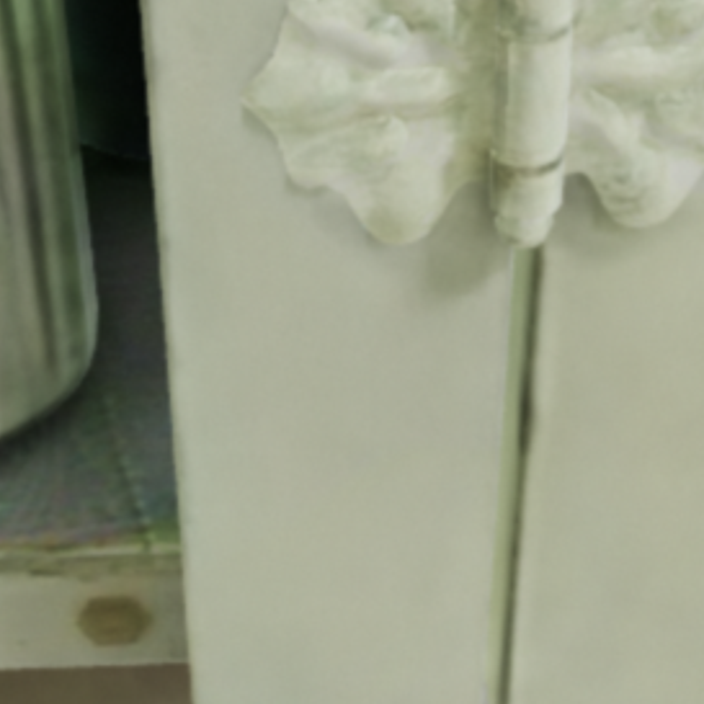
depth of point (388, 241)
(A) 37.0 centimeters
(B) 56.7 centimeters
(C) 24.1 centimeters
(C)
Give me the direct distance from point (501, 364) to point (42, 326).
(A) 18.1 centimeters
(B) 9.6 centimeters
(B)
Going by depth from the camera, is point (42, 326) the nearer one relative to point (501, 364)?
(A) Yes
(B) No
(B)
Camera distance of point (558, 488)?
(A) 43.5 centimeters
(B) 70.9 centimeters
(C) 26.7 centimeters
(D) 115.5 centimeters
(C)
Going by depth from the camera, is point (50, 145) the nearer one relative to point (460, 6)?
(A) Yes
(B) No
(B)
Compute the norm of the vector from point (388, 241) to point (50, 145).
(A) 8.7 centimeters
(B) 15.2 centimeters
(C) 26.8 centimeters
(A)
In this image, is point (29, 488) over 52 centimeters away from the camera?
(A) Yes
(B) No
(B)
